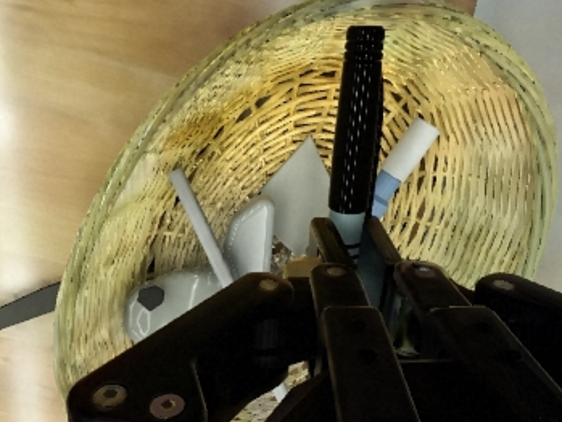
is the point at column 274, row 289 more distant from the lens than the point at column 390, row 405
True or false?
True.
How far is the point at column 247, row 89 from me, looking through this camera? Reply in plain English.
I'd say 20.9 centimetres.
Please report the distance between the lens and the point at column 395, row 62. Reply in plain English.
Roughly 20.9 centimetres.
